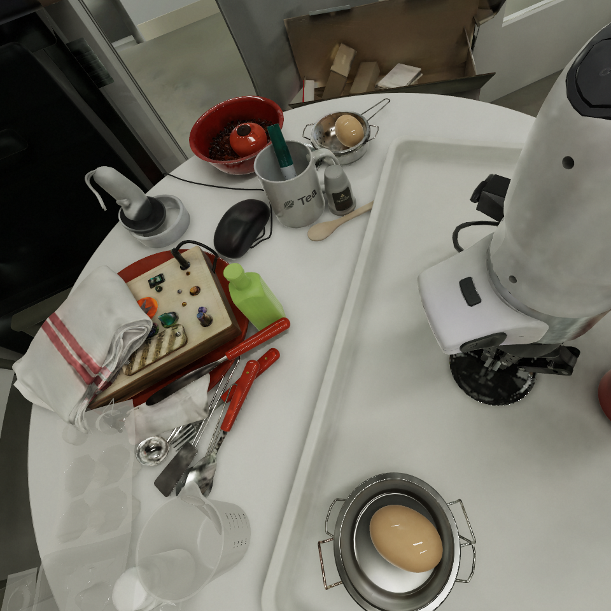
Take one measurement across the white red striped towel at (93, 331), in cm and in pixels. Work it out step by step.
Real size ≈ 19.9 cm
Opposite edges: (38, 405), (128, 287)
Size in pixels = √((128 − 38)² + (405 − 287)²) = 148 px
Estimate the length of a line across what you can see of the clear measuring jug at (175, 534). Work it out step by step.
Real size ≈ 8.2 cm
Opposite edges: (154, 509), (214, 579)
Size in pixels = √((214 − 154)² + (579 − 509)²) = 92 px
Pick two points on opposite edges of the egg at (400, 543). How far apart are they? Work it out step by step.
Real size ≈ 4.6 cm
Opposite edges: (385, 559), (426, 518)
Size in pixels = √((426 − 385)² + (559 − 518)²) = 58 px
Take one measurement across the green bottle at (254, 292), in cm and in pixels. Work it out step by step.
Real size ≈ 4.8 cm
Opposite edges: (236, 306), (266, 284)
Size in pixels = √((266 − 236)² + (306 − 284)²) = 37 px
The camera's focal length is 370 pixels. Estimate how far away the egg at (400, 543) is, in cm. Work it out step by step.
Distance = focal length × real size ÷ size in pixels = 370 × 4.6 ÷ 58 = 29.3 cm
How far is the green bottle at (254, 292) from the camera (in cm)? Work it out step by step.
Distance = focal length × real size ÷ size in pixels = 370 × 4.8 ÷ 37 = 48.0 cm
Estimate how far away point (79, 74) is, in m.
0.755
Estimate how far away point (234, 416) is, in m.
0.452
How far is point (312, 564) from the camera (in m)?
0.380
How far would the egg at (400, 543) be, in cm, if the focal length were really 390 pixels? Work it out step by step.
Distance = focal length × real size ÷ size in pixels = 390 × 4.6 ÷ 58 = 30.9 cm
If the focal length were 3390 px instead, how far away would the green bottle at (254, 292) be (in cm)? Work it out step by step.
Distance = focal length × real size ÷ size in pixels = 3390 × 4.8 ÷ 37 = 439.8 cm
